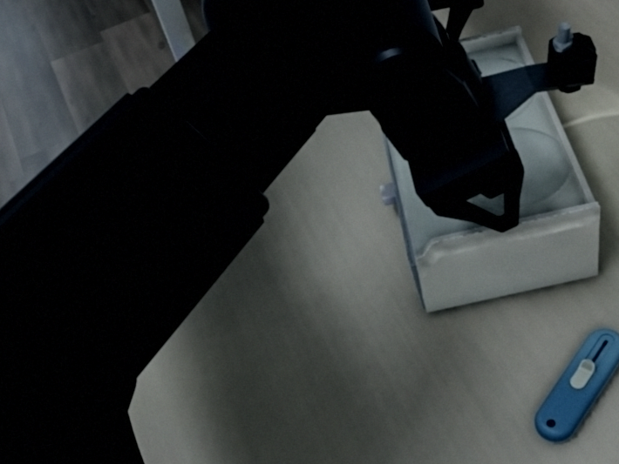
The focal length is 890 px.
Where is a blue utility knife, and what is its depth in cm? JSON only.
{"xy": [574, 382], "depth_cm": 65.7}
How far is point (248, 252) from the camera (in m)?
0.820
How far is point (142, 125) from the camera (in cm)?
39.4
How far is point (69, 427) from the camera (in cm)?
34.0
